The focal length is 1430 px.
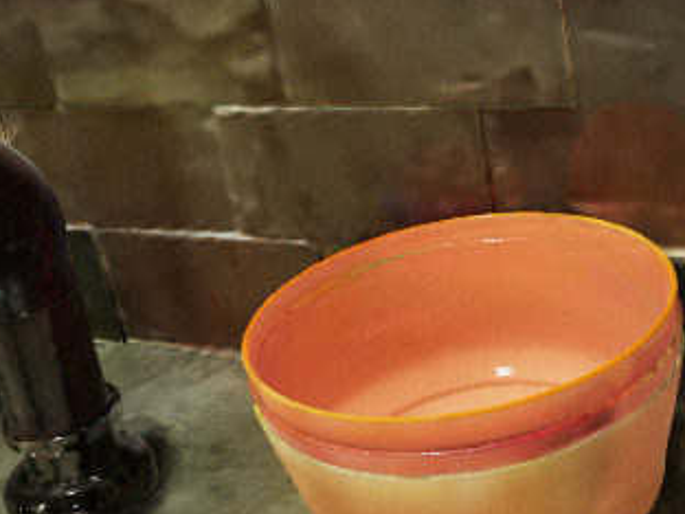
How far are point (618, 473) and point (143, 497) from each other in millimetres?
163

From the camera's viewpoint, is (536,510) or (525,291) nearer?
(536,510)

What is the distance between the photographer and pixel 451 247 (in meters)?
0.446

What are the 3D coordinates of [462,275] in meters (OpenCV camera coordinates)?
(0.038, 0.006, 0.447)

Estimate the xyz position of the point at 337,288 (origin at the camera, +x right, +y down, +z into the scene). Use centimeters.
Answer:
(-0.2, 1.0, 43.8)

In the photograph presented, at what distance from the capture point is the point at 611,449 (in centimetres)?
35.2

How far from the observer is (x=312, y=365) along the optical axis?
0.429 m

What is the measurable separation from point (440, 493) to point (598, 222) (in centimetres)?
11.3

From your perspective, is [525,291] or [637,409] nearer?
[637,409]

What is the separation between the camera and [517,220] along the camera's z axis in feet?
1.441

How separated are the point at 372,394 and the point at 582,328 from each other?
0.222ft

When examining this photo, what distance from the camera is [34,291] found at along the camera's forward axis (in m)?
0.424

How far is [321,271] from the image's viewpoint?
1.428 feet

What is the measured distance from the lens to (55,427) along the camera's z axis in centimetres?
43.9

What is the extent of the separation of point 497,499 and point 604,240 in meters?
0.104

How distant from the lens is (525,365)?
0.445m
